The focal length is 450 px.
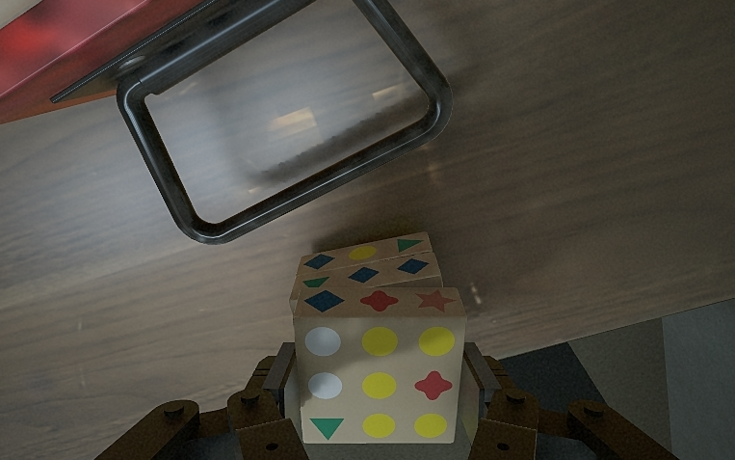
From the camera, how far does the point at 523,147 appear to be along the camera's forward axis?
186 mm

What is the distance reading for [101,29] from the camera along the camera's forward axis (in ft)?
0.286

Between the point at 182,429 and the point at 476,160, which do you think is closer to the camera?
the point at 182,429

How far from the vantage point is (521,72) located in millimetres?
175

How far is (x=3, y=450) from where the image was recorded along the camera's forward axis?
0.848 ft

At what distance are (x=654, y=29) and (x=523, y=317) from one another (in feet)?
0.435

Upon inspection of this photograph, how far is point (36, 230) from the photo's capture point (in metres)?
0.202

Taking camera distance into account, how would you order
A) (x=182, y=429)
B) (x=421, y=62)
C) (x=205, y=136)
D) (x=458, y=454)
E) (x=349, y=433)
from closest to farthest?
1. (x=182, y=429)
2. (x=421, y=62)
3. (x=349, y=433)
4. (x=205, y=136)
5. (x=458, y=454)

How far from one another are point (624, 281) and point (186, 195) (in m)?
0.196

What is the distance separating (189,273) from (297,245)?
0.176 ft

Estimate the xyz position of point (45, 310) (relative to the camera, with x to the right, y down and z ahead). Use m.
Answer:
(-0.157, 0.039, 0.219)

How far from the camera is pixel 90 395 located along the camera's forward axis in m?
0.241

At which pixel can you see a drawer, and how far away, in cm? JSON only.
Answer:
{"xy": [64, 70], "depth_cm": 9.8}

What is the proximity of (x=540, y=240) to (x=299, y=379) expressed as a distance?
12.3cm

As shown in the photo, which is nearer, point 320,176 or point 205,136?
point 320,176

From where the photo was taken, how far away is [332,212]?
19.8 centimetres

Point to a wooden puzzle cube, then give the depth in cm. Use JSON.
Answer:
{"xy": [388, 304], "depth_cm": 15.0}

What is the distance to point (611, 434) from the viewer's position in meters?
0.105

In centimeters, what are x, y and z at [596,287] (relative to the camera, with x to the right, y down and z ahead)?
(10.9, 2.8, 21.4)
